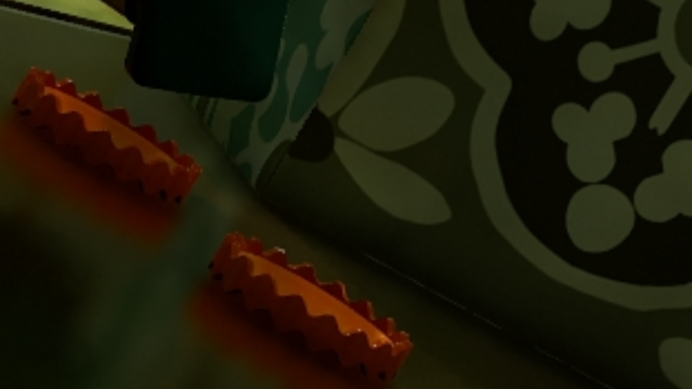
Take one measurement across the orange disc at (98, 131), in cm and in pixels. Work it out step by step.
True span ~ 3.2 cm
Edges: (19, 86), (193, 186)
Span in the image = sqrt((193 - 19)**2 + (186 - 86)**2) = 201 px
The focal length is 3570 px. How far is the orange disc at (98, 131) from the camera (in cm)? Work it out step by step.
Depth = focal length * true span / span in the image = 3570 * 3.2 / 201 = 56.8 cm
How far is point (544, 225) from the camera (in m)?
0.628
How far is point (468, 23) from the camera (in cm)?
61.5
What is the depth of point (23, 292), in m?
0.444
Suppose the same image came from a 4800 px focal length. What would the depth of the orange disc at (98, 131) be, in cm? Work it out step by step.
Depth = focal length * true span / span in the image = 4800 * 3.2 / 201 = 76.4 cm
